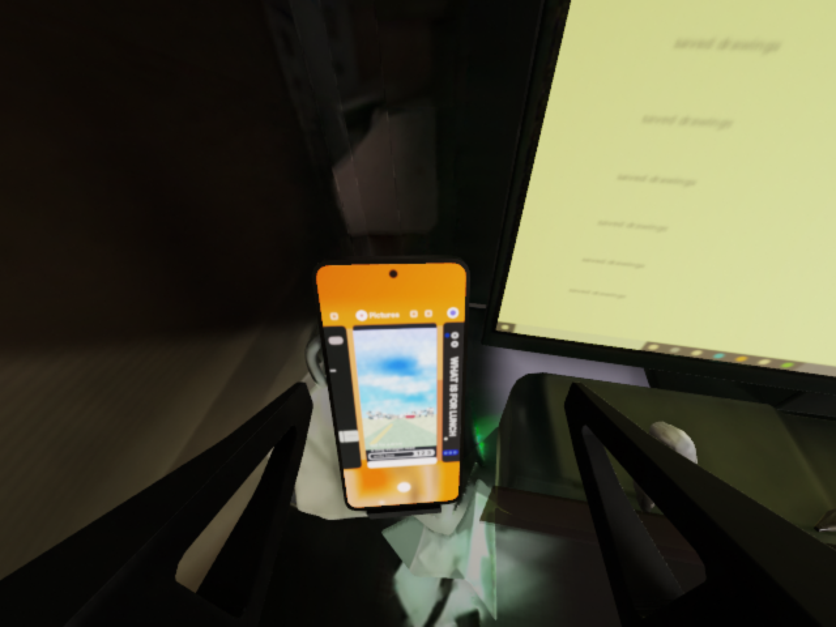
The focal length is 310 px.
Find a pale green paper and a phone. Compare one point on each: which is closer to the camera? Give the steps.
Pale green paper: pixel (423, 545), depth ≈ 20.5 cm
Phone: pixel (375, 383), depth ≈ 17.8 cm
Comparison: 17.8 < 20.5
Closer to the camera: phone
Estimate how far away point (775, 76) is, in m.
0.10
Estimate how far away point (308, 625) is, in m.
0.18
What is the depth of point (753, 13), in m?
0.09
